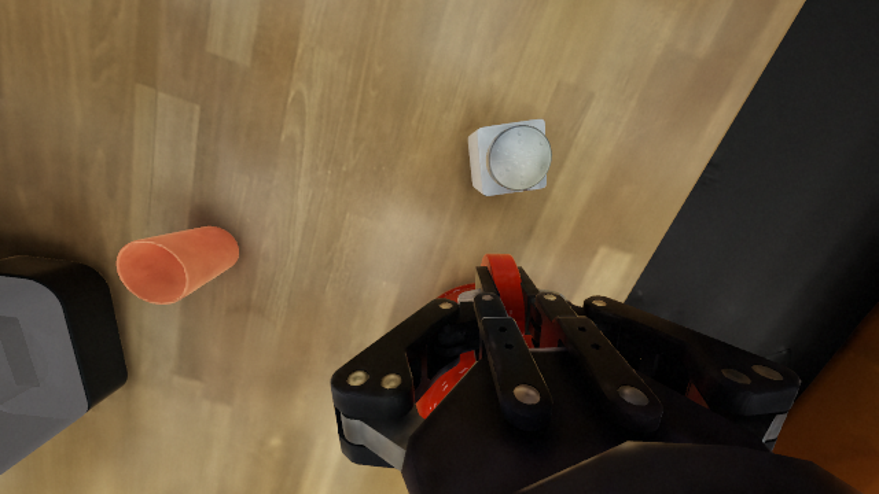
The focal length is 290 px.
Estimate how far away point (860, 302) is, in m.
1.058
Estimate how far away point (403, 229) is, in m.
0.214
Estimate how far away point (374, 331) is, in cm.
24.0
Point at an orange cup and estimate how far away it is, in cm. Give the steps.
Location: (169, 257)
Edge pixels: (172, 233), (185, 296)
Size in the image = √((185 - 172)² + (296 - 233)²) = 64 px
Physical size ≈ 3.9 cm
Depth = focal length × physical size / size in the image = 290 × 3.9 / 64 = 17.7 cm
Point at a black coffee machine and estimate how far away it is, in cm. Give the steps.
Location: (83, 294)
Edge pixels: (40, 258), (122, 386)
Size in the image = √((122 - 40)² + (386 - 258)²) = 152 px
Physical size ≈ 11.6 cm
Depth = focal length × physical size / size in the image = 290 × 11.6 / 152 = 22.1 cm
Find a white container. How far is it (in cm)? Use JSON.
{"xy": [521, 162], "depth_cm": 13.6}
